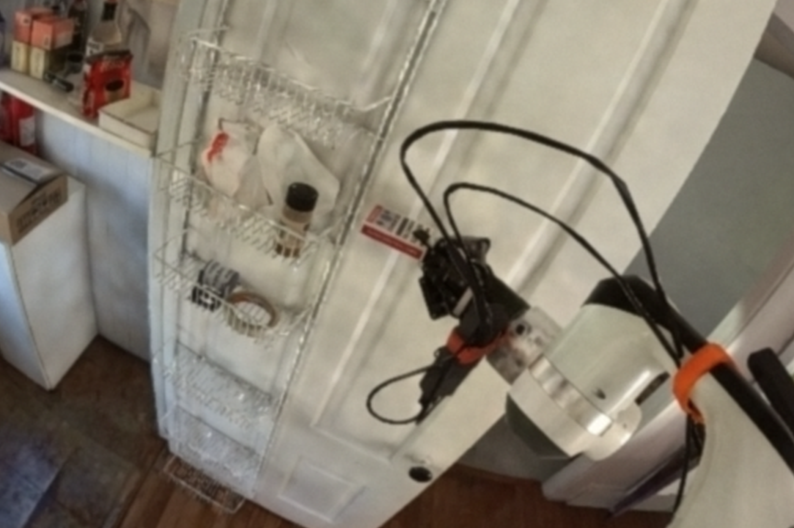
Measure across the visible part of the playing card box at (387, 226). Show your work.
Actual span ≈ 7.6 cm
Edge pixels: (366, 216), (419, 241)
Span in the image = √((419 - 366)² + (241 - 216)²) = 59 px
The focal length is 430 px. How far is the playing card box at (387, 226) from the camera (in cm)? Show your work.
Depth = focal length × actual span / span in the image = 430 × 7.6 / 59 = 55.4 cm
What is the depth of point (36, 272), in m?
1.02
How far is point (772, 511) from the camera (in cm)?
12.1
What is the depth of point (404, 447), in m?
0.88
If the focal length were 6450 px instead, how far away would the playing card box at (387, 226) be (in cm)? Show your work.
Depth = focal length × actual span / span in the image = 6450 × 7.6 / 59 = 830.8 cm
